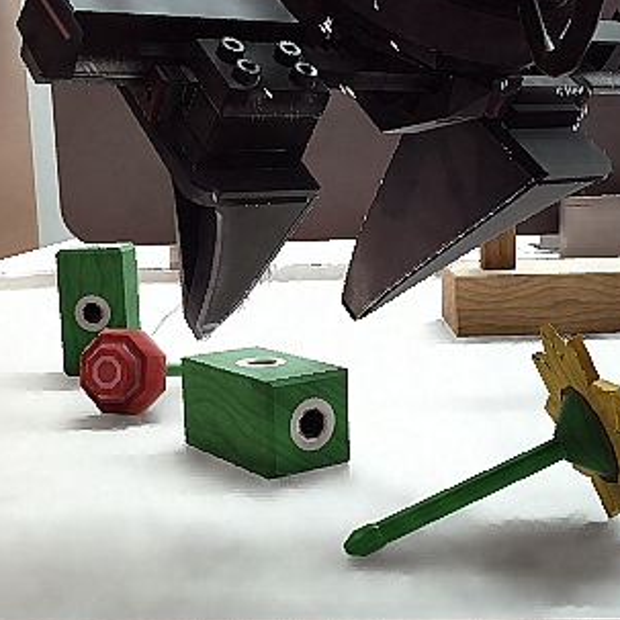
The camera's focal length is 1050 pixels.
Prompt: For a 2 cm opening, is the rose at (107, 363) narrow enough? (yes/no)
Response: no

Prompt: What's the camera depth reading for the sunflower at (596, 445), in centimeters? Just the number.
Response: 23.0

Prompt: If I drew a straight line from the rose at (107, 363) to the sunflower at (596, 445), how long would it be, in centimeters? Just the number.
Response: 18.8

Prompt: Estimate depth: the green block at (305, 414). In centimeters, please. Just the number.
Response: 30.4

